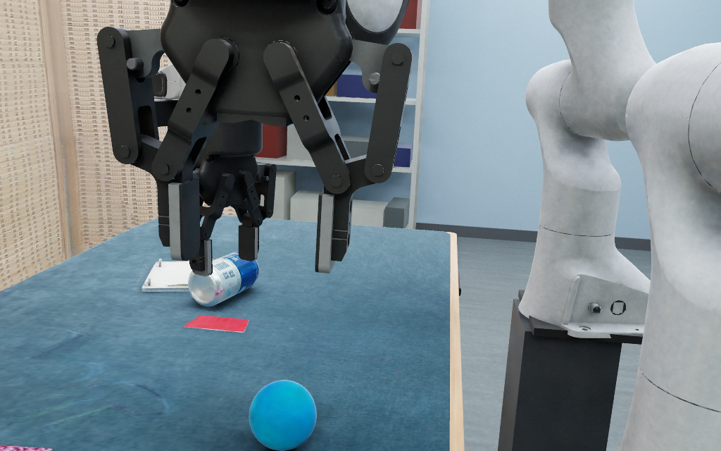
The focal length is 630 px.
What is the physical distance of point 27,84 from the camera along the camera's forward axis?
148.4 cm

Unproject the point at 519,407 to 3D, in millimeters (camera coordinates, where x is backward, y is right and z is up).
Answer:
(-963, 243, -278)

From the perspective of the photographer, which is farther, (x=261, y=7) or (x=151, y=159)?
(x=151, y=159)

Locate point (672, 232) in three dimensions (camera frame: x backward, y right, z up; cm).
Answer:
(-45.8, 22.6, -0.5)

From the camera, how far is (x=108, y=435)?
62.4 cm

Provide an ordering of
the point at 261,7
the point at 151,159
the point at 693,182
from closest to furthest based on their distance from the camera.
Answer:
the point at 261,7, the point at 151,159, the point at 693,182

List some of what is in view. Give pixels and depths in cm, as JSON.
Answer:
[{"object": "blue ball", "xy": [286, 402], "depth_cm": 58.7}]

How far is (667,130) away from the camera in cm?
45.4

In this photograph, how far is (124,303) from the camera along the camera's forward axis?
0.969 meters

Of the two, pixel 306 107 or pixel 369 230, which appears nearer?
pixel 306 107

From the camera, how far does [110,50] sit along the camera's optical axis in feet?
0.896

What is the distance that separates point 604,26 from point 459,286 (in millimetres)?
548

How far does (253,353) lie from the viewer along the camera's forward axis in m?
0.818

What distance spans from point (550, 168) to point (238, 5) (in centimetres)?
74.2

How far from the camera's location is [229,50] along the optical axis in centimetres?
26.2

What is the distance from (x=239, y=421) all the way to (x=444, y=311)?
0.430 metres

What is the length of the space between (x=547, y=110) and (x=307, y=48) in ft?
2.421

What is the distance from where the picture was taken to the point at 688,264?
1.451ft
